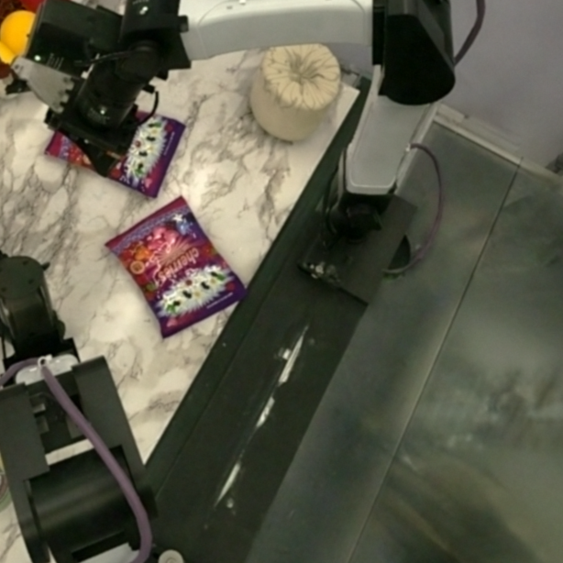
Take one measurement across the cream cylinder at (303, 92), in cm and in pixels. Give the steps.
True size ≈ 12.0 cm
Edges: (255, 74), (331, 103)
Apparent size = √((331 - 255)² + (103 - 74)²) = 81 px
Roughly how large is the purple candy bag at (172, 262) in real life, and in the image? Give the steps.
True size ≈ 16.6 cm
Edges: (144, 218), (207, 318)
Apparent size = √((207 - 144)² + (318 - 218)²) = 118 px
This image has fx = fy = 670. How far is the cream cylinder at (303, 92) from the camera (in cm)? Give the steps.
Depth = focal length · true size / apparent size = 670 · 12.0 / 81 = 99.3 cm
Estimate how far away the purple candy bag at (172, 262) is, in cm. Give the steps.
Depth = focal length · true size / apparent size = 670 · 16.6 / 118 = 94.3 cm
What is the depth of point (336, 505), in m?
0.850
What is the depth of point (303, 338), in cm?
92.4
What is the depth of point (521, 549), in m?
0.856
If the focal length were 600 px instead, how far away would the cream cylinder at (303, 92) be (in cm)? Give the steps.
Depth = focal length · true size / apparent size = 600 · 12.0 / 81 = 88.9 cm
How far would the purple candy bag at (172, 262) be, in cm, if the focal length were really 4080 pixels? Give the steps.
Depth = focal length · true size / apparent size = 4080 · 16.6 / 118 = 574.0 cm
